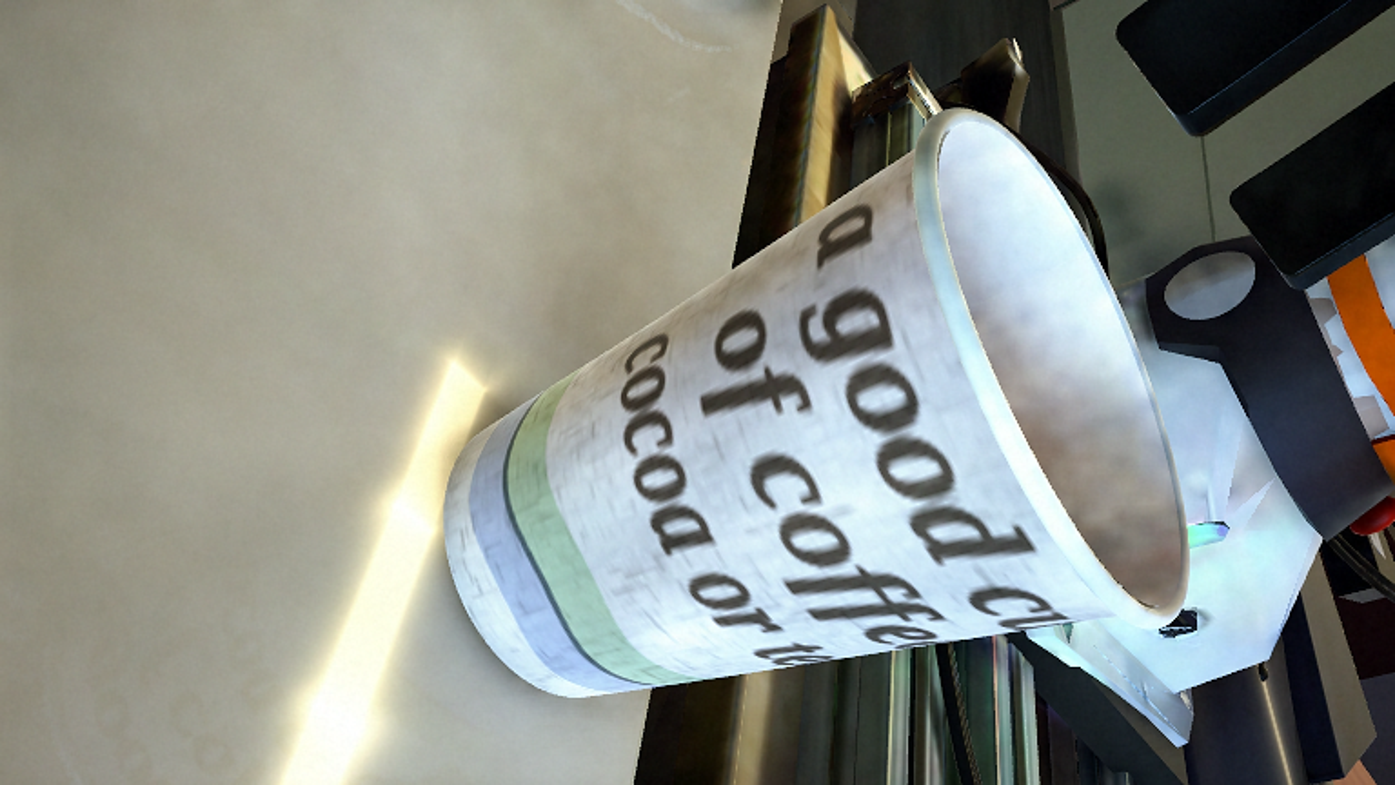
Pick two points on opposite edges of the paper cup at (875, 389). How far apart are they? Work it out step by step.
Physical span ≈ 12.7 cm
Endpoints: (472, 438), (1140, 357)
Span in the image = √((1140 - 472)² + (438 - 357)²) = 673 px
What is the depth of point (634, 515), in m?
0.208
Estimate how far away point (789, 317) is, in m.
0.190
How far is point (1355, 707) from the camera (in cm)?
92.4
